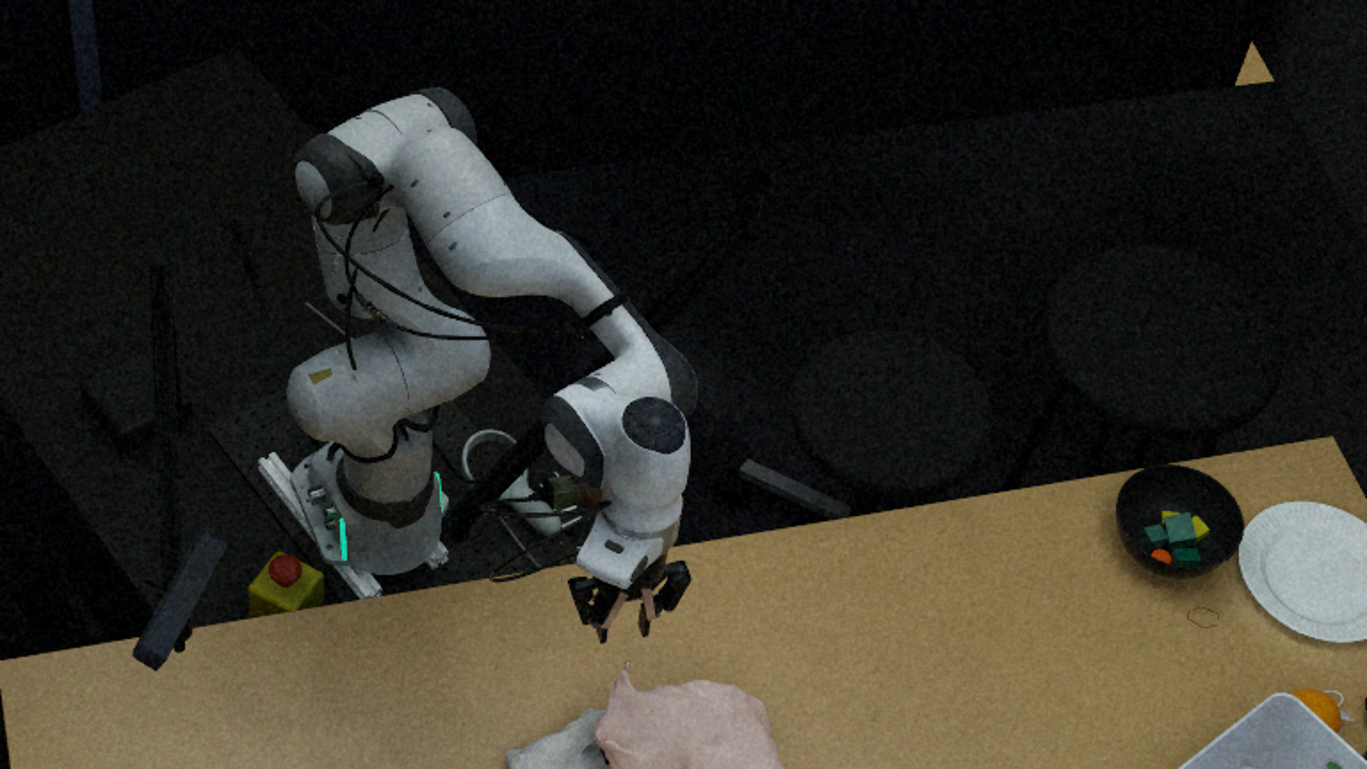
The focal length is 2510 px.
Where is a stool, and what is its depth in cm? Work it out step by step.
Location: (917, 417)
Opposite edges: (792, 392), (926, 496)
Apparent span = sqrt((926 - 792)^2 + (496 - 392)^2) = 170 px
Real span: about 28.5 cm
Distance from the camera = focal length * real span / apparent span = 2510 * 28.5 / 170 = 420.8 cm
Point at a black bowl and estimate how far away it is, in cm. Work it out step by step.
Location: (1182, 483)
Opposite edges: (1116, 522), (1244, 522)
Apparent span = 1244 - 1116 = 128 px
Real span: about 17.6 cm
Distance from the camera = focal length * real span / apparent span = 2510 * 17.6 / 128 = 345.1 cm
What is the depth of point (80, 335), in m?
3.50
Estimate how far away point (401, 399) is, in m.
3.00
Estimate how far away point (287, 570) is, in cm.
317.8
